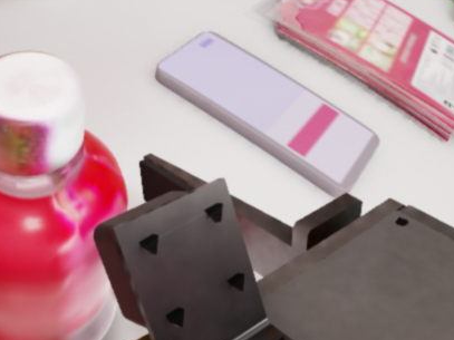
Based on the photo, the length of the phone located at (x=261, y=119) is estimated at 155 mm.
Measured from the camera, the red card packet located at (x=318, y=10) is 444 mm away.
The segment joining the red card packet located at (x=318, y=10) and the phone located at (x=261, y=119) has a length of 159 mm.
